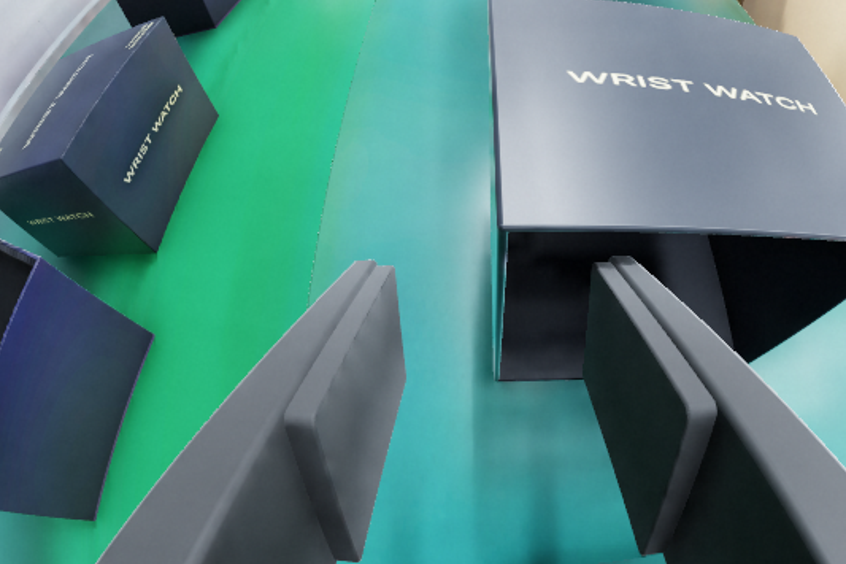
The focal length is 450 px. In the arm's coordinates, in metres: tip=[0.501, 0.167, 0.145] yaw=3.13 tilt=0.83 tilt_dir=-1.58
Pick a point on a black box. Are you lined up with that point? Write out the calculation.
Black box: at (721, 154)
Where the gripper would land if lowered vertically: (493, 406)
Gap right in the picture ≈ 0.043 m
Gap up in the picture ≈ 0.024 m
Picture right, in the arm's axes = (cos(yaw), sin(yaw)) = (cos(3.13), sin(3.13)) = (-1.000, 0.012)
Picture up, in the arm's axes = (-sin(yaw), cos(yaw)) = (-0.012, -1.000)
Move = gap right × picture right + gap up × picture up = 0.043 × (-1.000, 0.012) + 0.024 × (-0.012, -1.000) = (-0.043, -0.023) m
Goal = tip + move = (0.501, 0.167) + (-0.043, -0.023) = (0.458, 0.144) m
Distance to move = √((-0.043)² + (-0.023)²) = 0.049 m
Lined up (within 0.02 m)? 0.049 ≥ 0.02, so no
